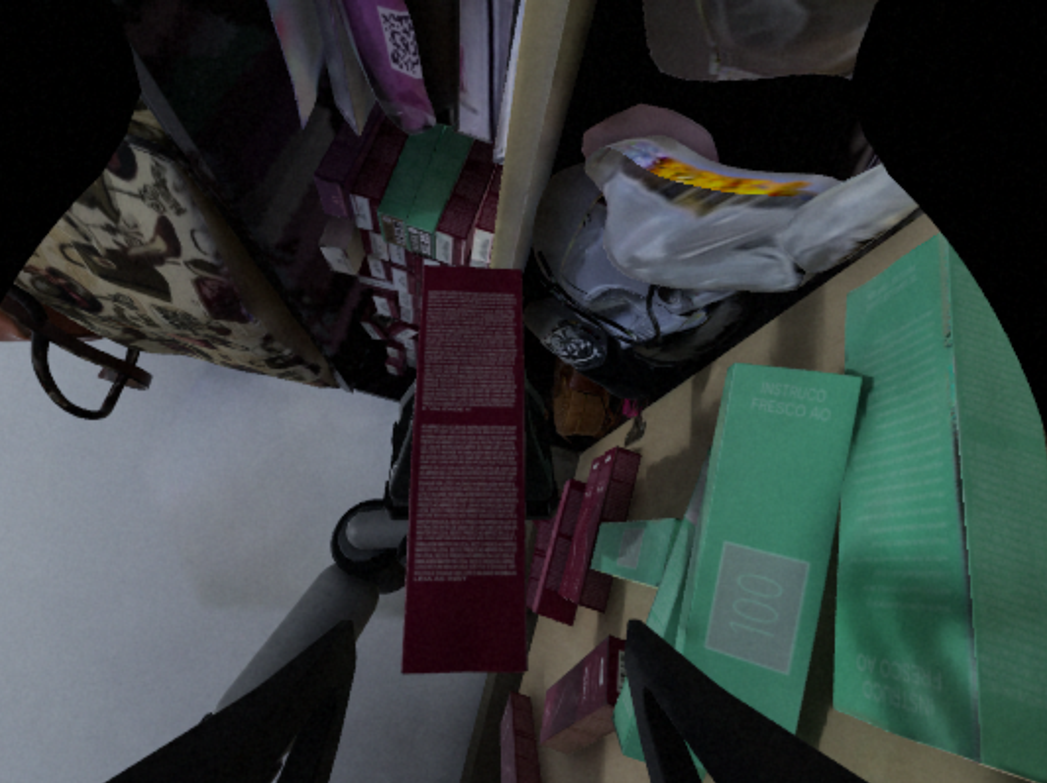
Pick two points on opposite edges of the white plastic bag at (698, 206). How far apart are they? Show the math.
True size ~ 15.9 cm
Opposite edges: (589, 178), (860, 249)
Size in the image = sqrt((860 - 589)**2 + (249 - 178)**2) = 280 px
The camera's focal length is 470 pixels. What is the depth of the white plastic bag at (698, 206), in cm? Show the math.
Depth = focal length * true size / size in the image = 470 * 15.9 / 280 = 26.7 cm
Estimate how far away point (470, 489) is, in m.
0.194
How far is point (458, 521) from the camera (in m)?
0.190
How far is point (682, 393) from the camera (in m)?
0.466
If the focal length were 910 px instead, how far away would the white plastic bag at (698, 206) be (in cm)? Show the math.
Depth = focal length * true size / size in the image = 910 * 15.9 / 280 = 51.7 cm
